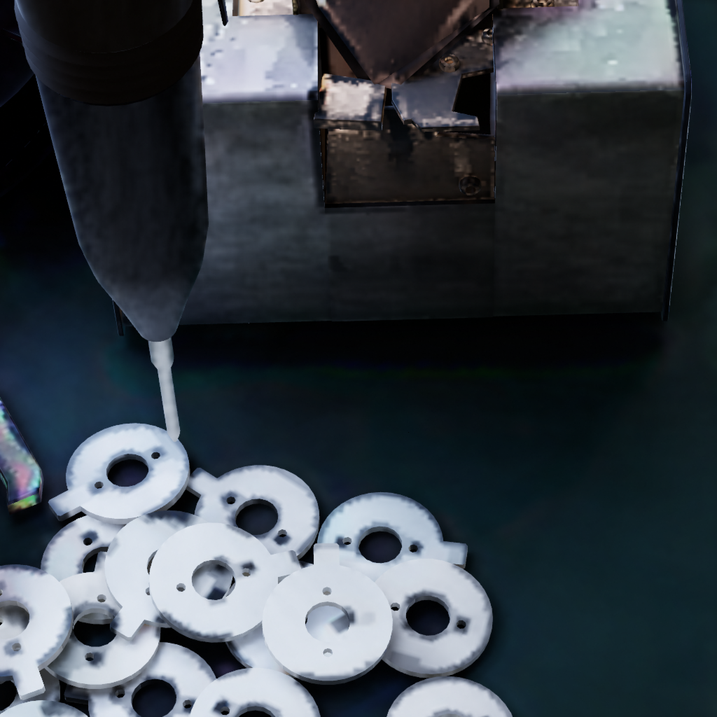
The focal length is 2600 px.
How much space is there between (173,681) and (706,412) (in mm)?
135

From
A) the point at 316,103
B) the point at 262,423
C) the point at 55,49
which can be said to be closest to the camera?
the point at 55,49

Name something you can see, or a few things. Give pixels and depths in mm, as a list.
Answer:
- washer [305, 648]: 541 mm

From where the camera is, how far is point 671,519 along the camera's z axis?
1.857 feet

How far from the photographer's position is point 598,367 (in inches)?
23.29

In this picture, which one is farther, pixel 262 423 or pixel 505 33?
pixel 262 423

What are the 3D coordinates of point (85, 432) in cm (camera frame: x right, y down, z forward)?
(-6.1, 1.7, 58.5)

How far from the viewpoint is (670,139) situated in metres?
0.547

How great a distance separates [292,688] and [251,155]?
11.2 cm

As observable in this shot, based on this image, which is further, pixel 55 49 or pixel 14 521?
pixel 14 521

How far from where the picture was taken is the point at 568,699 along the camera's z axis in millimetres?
540

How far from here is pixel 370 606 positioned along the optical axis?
54.7 cm

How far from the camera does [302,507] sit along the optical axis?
568 mm

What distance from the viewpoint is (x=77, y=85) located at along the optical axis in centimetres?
44.7

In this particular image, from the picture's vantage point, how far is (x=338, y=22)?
1.760ft

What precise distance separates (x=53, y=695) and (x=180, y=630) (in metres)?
0.030

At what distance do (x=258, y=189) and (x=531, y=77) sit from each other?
0.213 feet

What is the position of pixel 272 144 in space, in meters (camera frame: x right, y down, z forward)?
(-0.018, -0.045, 0.547)
